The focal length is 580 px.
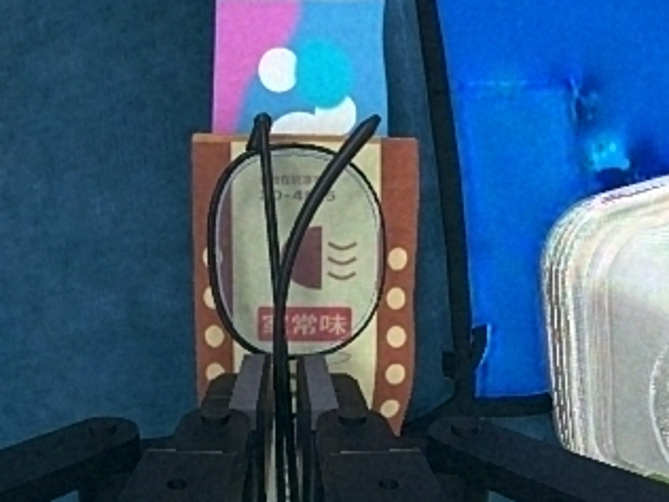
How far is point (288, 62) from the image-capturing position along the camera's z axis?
168 millimetres

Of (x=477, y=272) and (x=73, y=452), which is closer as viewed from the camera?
(x=73, y=452)

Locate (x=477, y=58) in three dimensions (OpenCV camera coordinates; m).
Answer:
(0.058, -0.077, 0.218)

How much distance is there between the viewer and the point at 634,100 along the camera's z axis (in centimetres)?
22.6

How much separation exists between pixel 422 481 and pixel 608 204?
17.6 cm

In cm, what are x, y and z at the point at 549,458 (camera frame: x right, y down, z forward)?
(3.3, 3.1, 7.8)

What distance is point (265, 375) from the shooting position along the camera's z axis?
118 mm

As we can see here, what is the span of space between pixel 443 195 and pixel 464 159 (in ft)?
0.056

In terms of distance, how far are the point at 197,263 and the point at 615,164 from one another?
182mm

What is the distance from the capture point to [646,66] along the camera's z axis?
225 millimetres

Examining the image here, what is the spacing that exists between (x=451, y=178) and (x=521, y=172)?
0.031m

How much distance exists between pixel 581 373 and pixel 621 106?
0.377 ft

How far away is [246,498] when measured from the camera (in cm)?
9.1

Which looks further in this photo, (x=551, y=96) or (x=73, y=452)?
(x=551, y=96)

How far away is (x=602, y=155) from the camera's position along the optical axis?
0.748 ft

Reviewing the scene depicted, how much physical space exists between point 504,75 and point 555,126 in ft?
0.099

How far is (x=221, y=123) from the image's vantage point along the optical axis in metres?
0.169

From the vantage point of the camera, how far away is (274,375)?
12.9 centimetres

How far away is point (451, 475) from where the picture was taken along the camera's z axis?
85 mm

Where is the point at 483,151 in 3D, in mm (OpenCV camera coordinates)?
(60, -40, 223)
